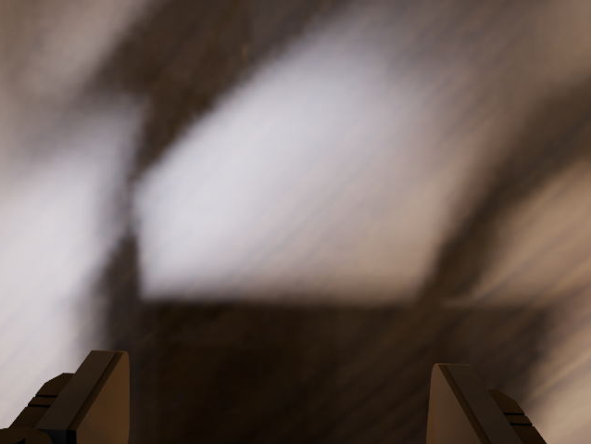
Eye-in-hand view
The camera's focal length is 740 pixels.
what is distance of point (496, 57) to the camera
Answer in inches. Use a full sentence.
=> The estimated depth of point (496, 57) from the camera is 5.6 in.
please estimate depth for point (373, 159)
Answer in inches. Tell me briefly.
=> By my estimate, point (373, 159) is 6.0 in from the camera.
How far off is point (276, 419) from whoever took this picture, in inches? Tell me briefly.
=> The camera sees point (276, 419) at a depth of 7.5 in.
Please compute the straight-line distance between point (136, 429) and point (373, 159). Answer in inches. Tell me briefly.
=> Going straight from point (136, 429) to point (373, 159) covers 3.8 in.
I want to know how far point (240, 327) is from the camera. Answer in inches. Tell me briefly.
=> Point (240, 327) has a depth from the camera of 6.9 in.
